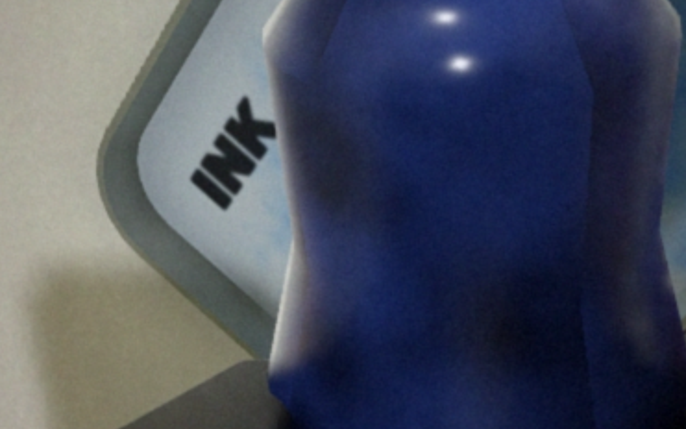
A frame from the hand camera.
[request] In this picture, how far from the camera is the stamp at 479,428?
[reply] About 0.054 meters.
[request] Please report the distance between the lens and the spot at 204,0.
[reply] 0.153 meters or so.
[request] what is the distance from camera to the spot at 269,191 minus the distance to the spot at 461,343
[reply] 0.112 meters, approximately.
[request] What is the distance between the camera and the spot at 570,368?
[reply] Depth: 0.054 meters.
[request] depth of the spot at 215,265
[reply] The spot at 215,265 sits about 0.175 meters away.
[request] Please tell me the depth of the spot at 187,50 as seen from the camera.
[reply] About 0.160 meters from the camera.
[request] How far apart, point to point, are the stamp at 479,428 and the spot at 187,50?
[reply] Estimated: 0.113 meters.
[request] What's the camera's distance to the spot at 450,261?
[reply] The spot at 450,261 sits about 0.051 meters away.
